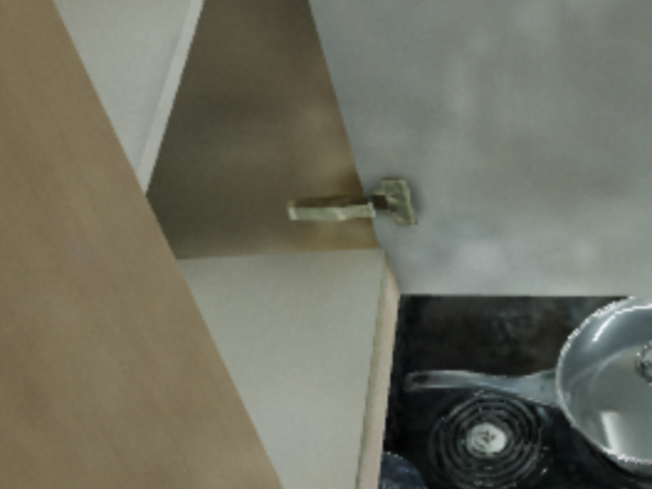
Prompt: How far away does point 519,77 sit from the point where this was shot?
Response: about 104.5cm

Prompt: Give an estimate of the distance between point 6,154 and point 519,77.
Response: about 60.6cm

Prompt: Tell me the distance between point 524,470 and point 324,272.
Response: about 61.8cm

